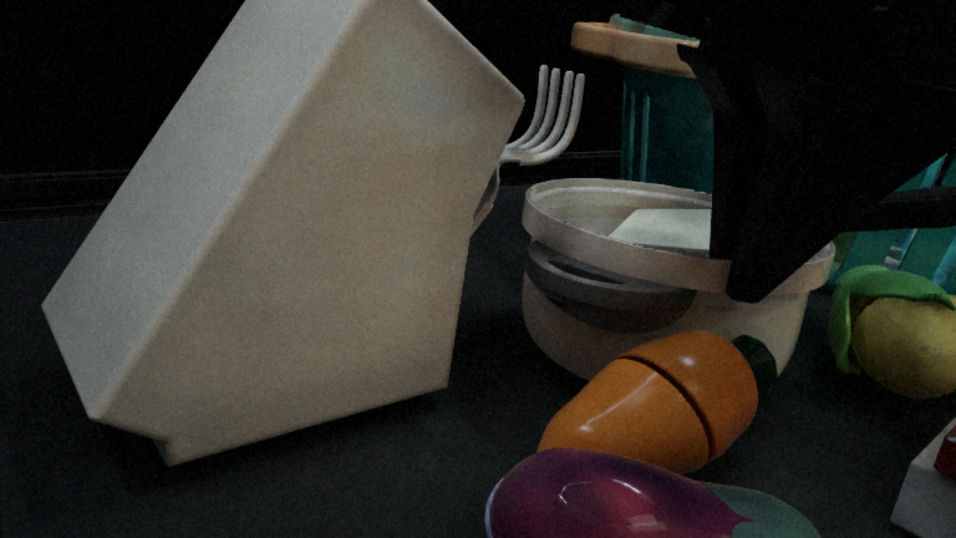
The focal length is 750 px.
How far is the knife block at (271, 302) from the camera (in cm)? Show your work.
Physical size ≈ 14.1 cm
Opposite edges: (165, 462), (456, 28)
Size in pixels = √((456 - 165)² + (462 - 28)²) = 523 px
Distance from the camera = focal length · physical size / size in pixels = 750 · 14.1 / 523 = 20.2 cm
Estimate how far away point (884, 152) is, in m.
0.21
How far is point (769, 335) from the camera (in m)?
0.26
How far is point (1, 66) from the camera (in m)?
0.37
